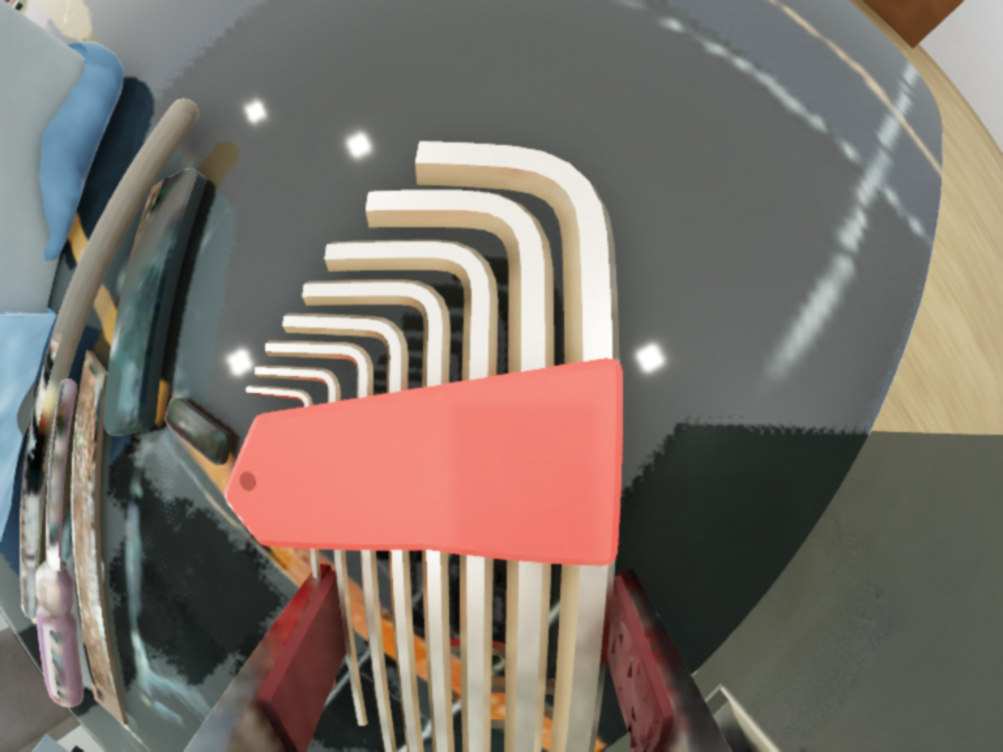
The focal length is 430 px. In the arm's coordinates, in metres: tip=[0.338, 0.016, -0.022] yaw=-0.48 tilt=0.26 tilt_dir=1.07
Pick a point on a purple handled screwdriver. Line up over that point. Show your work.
Purple handled screwdriver: at (59, 582)
Going straight down, the gripper lands at: (479, 563)
Gap right in the picture ~ -0.206 m
Gap up in the picture ~ -0.040 m
Picture right, in the arm's axes = (cos(yaw), sin(yaw)) = (cos(-0.48), sin(-0.48)) = (0.887, -0.462)
Picture up, in the arm's axes = (-sin(yaw), cos(yaw)) = (0.462, 0.887)
Move = gap right * picture right + gap up * picture up = -0.206 * (0.887, -0.462) + (-0.040) * (0.462, 0.887) = (-0.201, 0.060) m
New position = tip + move = (0.338, 0.016) + (-0.201, 0.060) = (0.137, 0.076) m
Distance to move = sqrt((-0.201)**2 + 0.060**2) = 0.210 m
Lined up before the move (within 0.02 m)? 0.210 >= 0.02, so no
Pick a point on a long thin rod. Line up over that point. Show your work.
Long thin rod: at (141, 180)
Going straight down, the gripper lands at: (479, 563)
Gap right in the picture ~ -0.136 m
Gap up in the picture ~ 0.136 m
Picture right, in the arm's axes = (cos(yaw), sin(yaw)) = (cos(-0.48), sin(-0.48)) = (0.887, -0.462)
Picture up, in the arm's axes = (-sin(yaw), cos(yaw)) = (0.462, 0.887)
Move = gap right * picture right + gap up * picture up = -0.136 * (0.887, -0.462) + 0.136 * (0.462, 0.887) = (-0.058, 0.183) m
New position = tip + move = (0.338, 0.016) + (-0.058, 0.183) = (0.280, 0.199) m
Distance to move = sqrt((-0.058)**2 + 0.183**2) = 0.192 m
Lined up before the move (within 0.02 m)? 0.192 >= 0.02, so no
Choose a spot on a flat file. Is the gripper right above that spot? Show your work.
Flat file: at (79, 508)
Going straight down, the gripper lands at: (479, 563)
Gap right in the picture ~ -0.186 m
Gap up in the picture ~ -0.001 m
Picture right, in the arm's axes = (cos(yaw), sin(yaw)) = (cos(-0.48), sin(-0.48)) = (0.887, -0.462)
Picture up, in the arm's axes = (-sin(yaw), cos(yaw)) = (0.462, 0.887)
Move = gap right * picture right + gap up * picture up = -0.186 * (0.887, -0.462) + (-0.001) * (0.462, 0.887) = (-0.165, 0.085) m
New position = tip + move = (0.338, 0.016) + (-0.165, 0.085) = (0.173, 0.101) m
Distance to move = sqrt((-0.165)**2 + 0.085**2) = 0.186 m
Lined up (within 0.02 m)? 0.186 >= 0.02, so no
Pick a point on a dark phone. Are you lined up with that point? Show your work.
Dark phone: at (178, 216)
Going straight down, the gripper lands at: (479, 563)
Gap right in the picture ~ -0.120 m
Gap up in the picture ~ 0.122 m
Picture right, in the arm's axes = (cos(yaw), sin(yaw)) = (cos(-0.48), sin(-0.48)) = (0.887, -0.462)
Picture up, in the arm's axes = (-sin(yaw), cos(yaw)) = (0.462, 0.887)
Move = gap right * picture right + gap up * picture up = -0.120 * (0.887, -0.462) + 0.122 * (0.462, 0.887) = (-0.050, 0.164) m
New position = tip + move = (0.338, 0.016) + (-0.050, 0.164) = (0.288, 0.180) m
Distance to move = sqrt((-0.050)**2 + 0.164**2) = 0.171 m
Lined up (within 0.02 m)? 0.171 >= 0.02, so no
